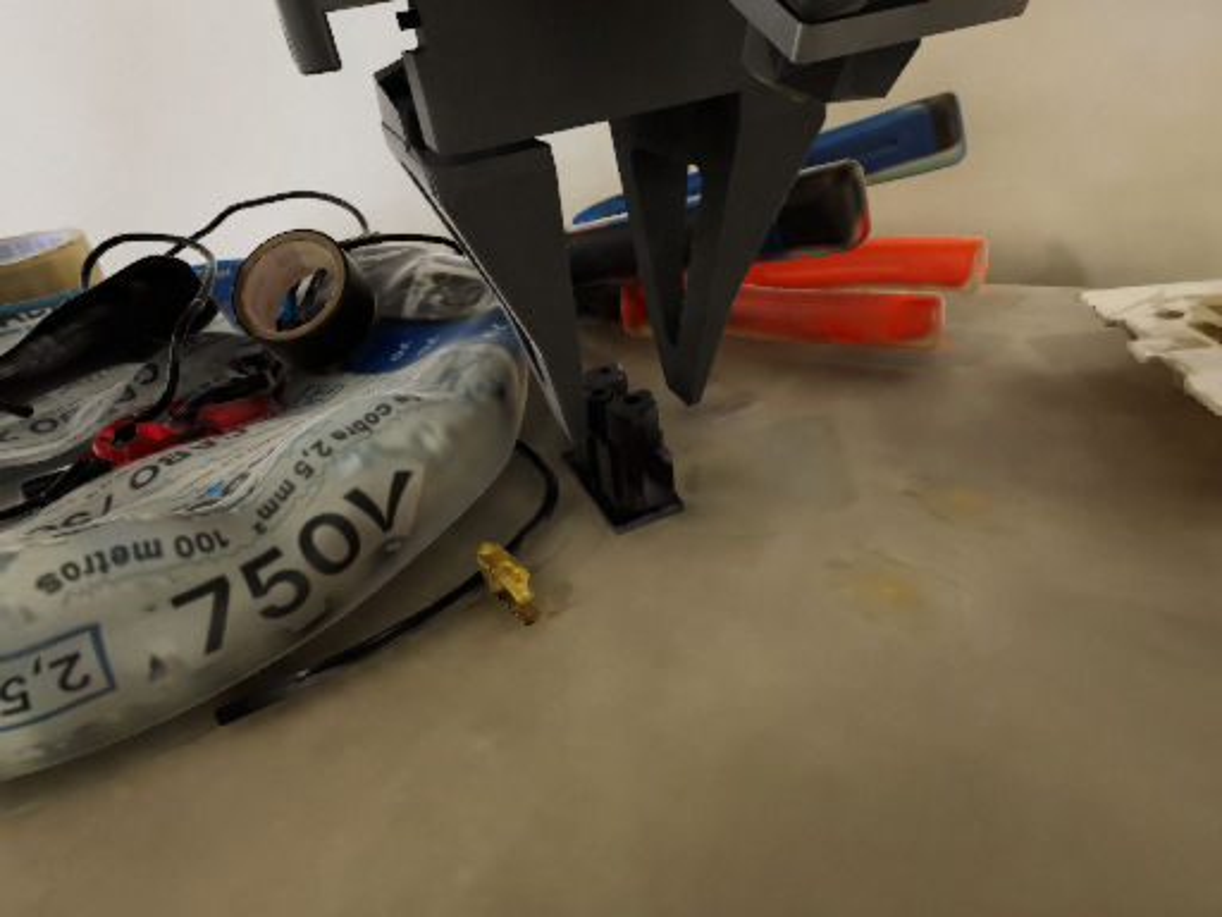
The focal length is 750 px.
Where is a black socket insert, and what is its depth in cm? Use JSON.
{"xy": [612, 462], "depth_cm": 17.4}
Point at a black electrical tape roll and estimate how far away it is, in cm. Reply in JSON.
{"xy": [247, 294], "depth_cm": 24.1}
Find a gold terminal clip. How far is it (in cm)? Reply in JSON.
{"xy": [495, 567], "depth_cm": 15.6}
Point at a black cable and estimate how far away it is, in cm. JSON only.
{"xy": [395, 634], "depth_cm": 15.3}
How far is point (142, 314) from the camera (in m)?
0.233
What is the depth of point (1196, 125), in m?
0.239
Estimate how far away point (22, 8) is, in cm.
54.4
